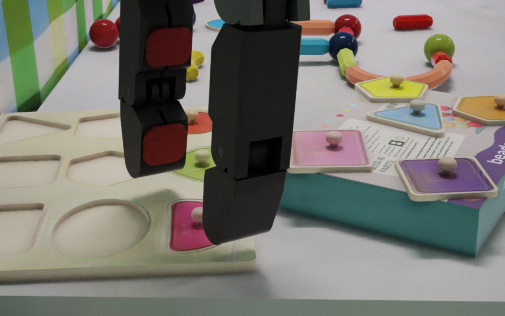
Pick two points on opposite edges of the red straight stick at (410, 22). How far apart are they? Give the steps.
Real size ≈ 5.3 cm
Edges: (392, 23), (432, 21)
Size in the image = √((432 - 392)² + (23 - 21)²) = 40 px
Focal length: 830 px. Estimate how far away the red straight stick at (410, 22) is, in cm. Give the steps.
Depth = focal length × real size / size in the image = 830 × 5.3 / 40 = 110.0 cm
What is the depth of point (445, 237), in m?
0.566
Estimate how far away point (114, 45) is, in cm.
103.9
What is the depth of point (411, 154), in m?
0.632
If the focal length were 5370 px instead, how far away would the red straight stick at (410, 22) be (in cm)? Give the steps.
Depth = focal length × real size / size in the image = 5370 × 5.3 / 40 = 711.5 cm
